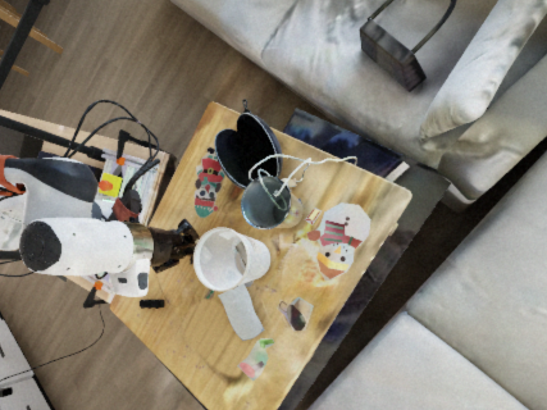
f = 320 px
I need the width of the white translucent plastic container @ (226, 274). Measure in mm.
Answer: 155 mm
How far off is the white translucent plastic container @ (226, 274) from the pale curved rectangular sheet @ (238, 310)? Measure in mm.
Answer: 84 mm
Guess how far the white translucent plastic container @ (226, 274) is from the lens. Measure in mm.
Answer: 658 mm
